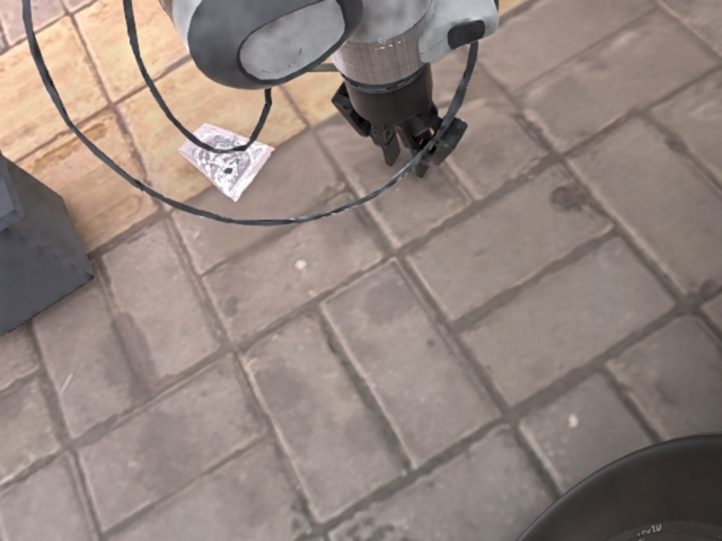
Say the depth of point [492, 81]. Report lengths in cm.
=> ~67 centimetres
Please estimate how far point [572, 374] lies from point [492, 81]. Report lengths in cm.
=> ~34 centimetres
What is the depth value of point [285, 169] (cm)?
=> ~69 centimetres
Point [98, 253] — depth (cm)?
=> ~70 centimetres
How far does the camera sit from point [572, 374] (cm)?
=> ~54 centimetres
